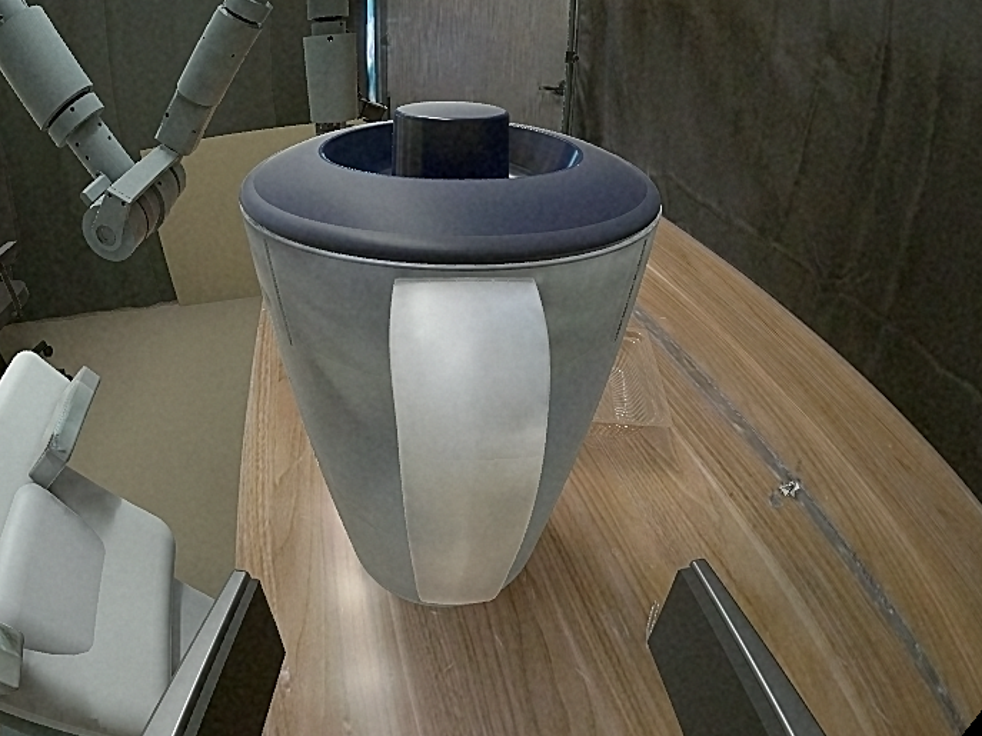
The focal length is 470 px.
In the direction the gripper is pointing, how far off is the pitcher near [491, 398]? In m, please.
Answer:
~0.021 meters
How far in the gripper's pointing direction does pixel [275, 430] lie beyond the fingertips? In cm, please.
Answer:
~29.1 centimeters
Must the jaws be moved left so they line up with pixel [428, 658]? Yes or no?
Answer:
Yes
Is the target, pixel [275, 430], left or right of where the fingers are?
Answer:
Left
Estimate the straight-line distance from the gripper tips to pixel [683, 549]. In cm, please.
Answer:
~29.6 centimeters
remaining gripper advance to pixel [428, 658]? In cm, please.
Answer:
~10.9 centimeters
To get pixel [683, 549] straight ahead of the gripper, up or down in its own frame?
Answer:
Down
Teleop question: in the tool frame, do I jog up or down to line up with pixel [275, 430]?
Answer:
Down
